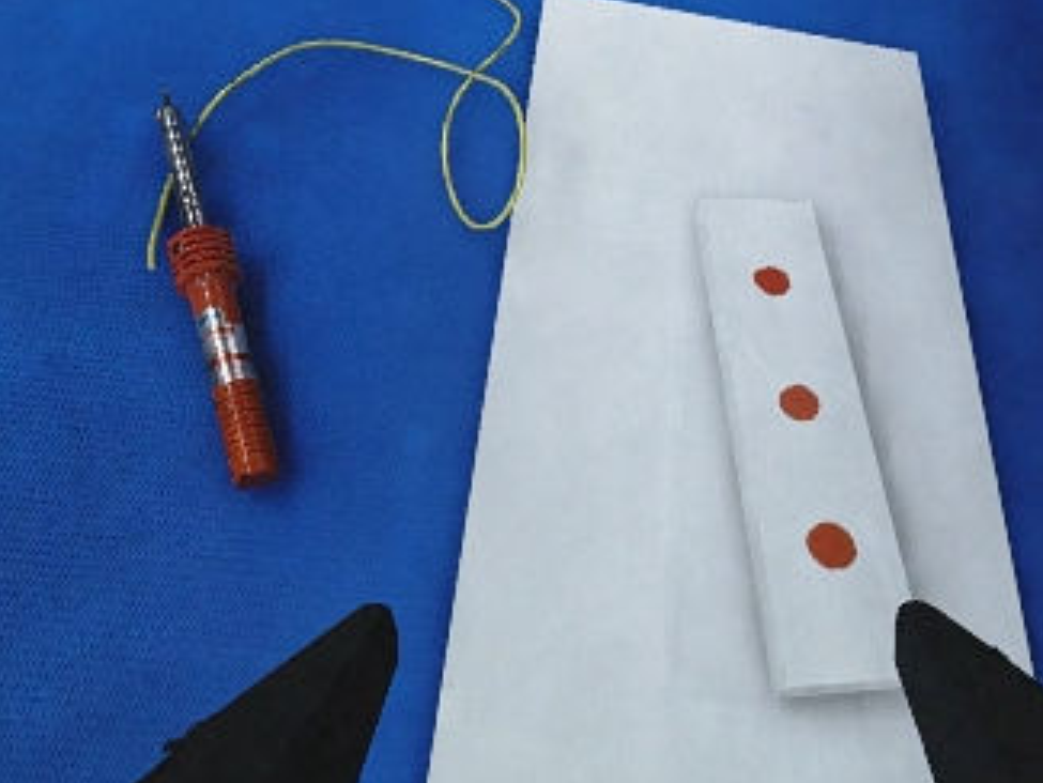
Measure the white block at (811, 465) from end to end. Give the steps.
True size ≈ 21.7 cm
Edge pixels: (768, 198), (849, 692)
Size in the image = √((849 - 768)² + (692 - 198)²) = 501 px
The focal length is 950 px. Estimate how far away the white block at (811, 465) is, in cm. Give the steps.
Distance = focal length × true size / size in the image = 950 × 21.7 / 501 = 41.1 cm
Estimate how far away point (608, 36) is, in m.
0.523
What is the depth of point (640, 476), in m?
0.379
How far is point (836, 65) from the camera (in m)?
0.547
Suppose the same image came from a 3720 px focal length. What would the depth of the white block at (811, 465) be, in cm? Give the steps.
Distance = focal length × true size / size in the image = 3720 × 21.7 / 501 = 161.1 cm
